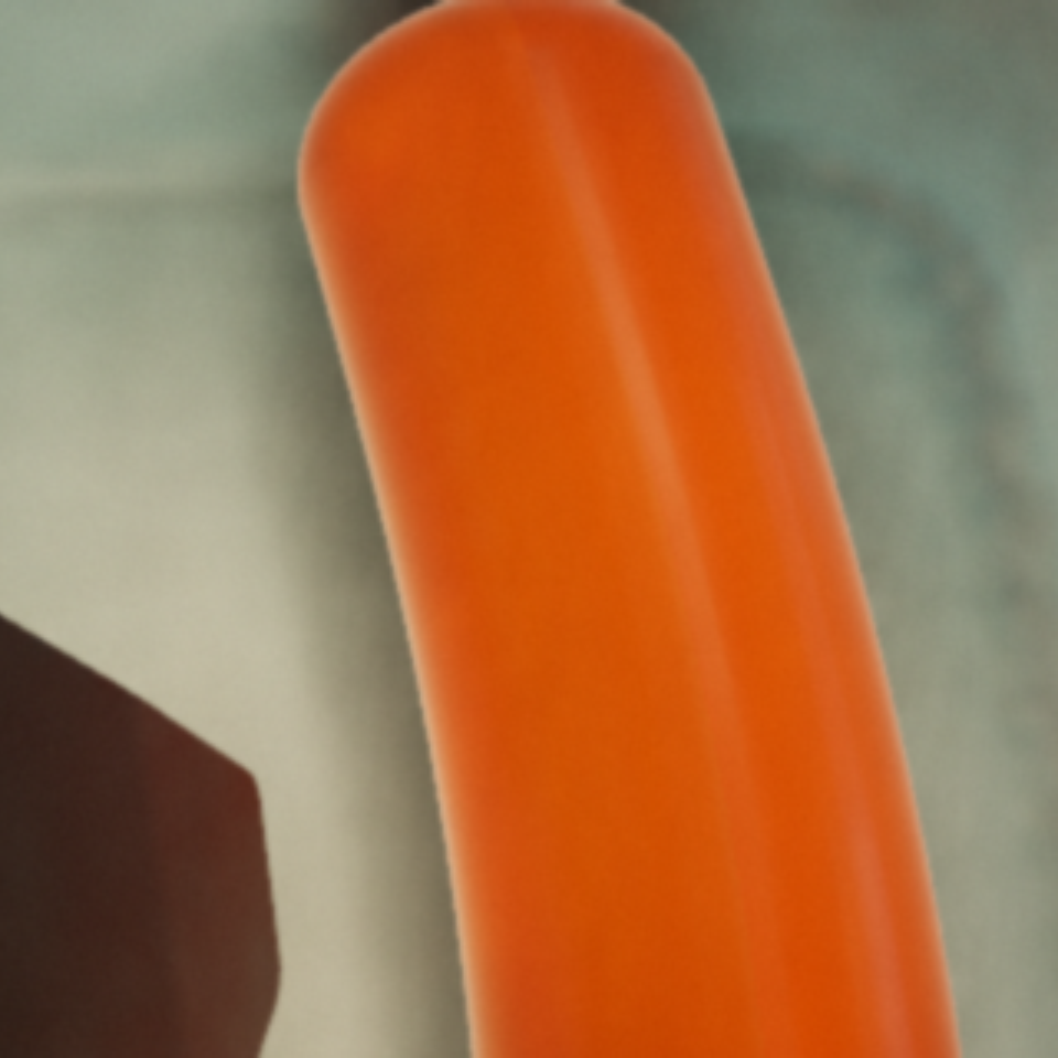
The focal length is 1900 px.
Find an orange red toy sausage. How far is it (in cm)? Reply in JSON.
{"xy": [656, 500], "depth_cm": 10.1}
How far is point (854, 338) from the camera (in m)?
0.138
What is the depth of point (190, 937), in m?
0.073
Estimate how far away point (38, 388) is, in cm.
12.5
